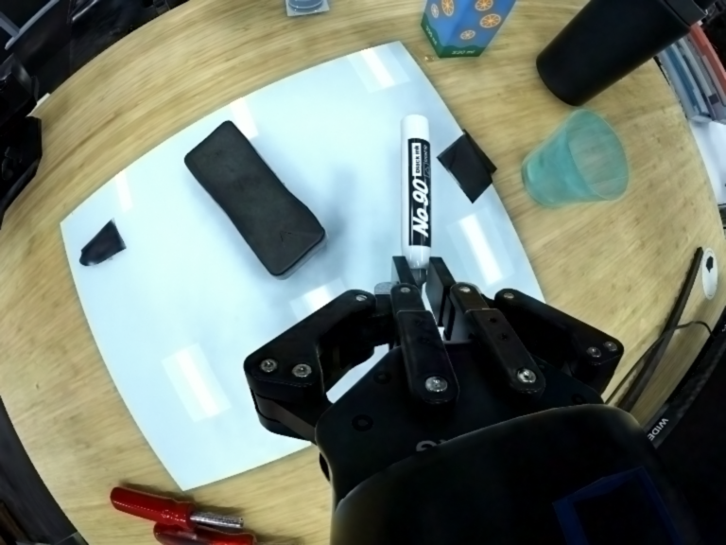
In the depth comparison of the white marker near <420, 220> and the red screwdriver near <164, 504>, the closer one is the white marker.
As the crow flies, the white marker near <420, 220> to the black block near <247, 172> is 13.0 cm.
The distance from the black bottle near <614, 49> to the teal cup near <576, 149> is 11.4 cm.
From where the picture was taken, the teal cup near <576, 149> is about 23.7 cm away.
